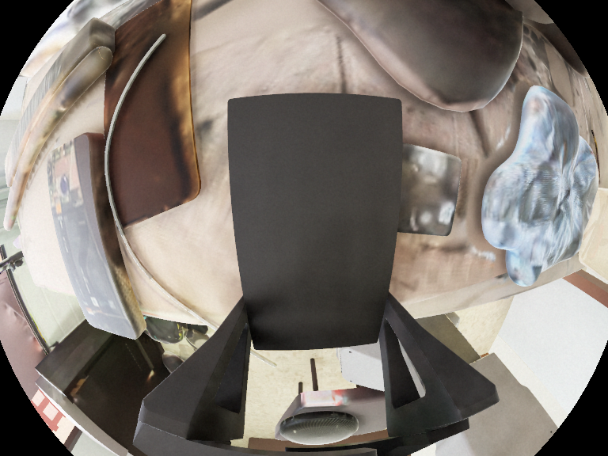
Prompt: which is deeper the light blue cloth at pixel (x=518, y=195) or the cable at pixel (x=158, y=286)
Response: the cable

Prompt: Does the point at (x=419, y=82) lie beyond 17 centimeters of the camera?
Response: no

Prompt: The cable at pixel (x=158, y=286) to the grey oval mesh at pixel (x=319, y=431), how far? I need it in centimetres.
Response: roughly 94.8 centimeters

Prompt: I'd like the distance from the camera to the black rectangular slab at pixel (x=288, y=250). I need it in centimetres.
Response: roughly 9.4 centimeters

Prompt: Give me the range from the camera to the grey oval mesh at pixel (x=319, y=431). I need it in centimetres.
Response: roughly 63.4 centimeters

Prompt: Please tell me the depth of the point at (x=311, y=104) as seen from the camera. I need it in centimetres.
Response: roughly 7.9 centimeters

